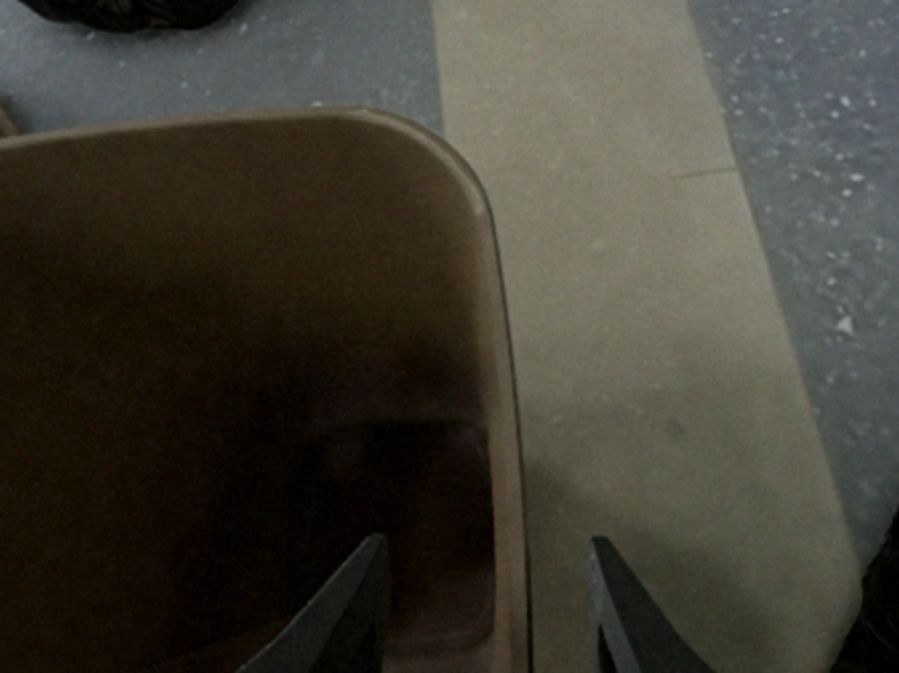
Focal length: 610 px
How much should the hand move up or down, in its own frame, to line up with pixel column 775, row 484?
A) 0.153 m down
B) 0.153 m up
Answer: A)
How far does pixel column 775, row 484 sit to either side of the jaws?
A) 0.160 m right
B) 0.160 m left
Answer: A)
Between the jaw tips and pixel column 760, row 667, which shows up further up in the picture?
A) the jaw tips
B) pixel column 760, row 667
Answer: A)
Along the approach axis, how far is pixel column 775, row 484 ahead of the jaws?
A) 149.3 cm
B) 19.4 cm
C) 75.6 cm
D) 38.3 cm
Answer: B)
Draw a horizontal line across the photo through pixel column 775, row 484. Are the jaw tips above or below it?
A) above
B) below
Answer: B)
